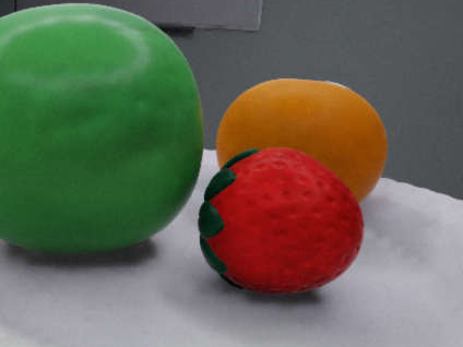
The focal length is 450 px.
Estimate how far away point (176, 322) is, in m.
0.110
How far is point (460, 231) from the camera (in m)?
0.166
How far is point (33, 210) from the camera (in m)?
0.112
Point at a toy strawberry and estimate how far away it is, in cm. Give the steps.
Position in the image: (270, 210)
Edge pixels: (197, 220), (363, 220)
Size in the image = 363 - 197 = 166 px
Actual size ≈ 4.3 cm
Depth = focal length · actual size / size in the image = 450 · 4.3 / 166 = 11.7 cm
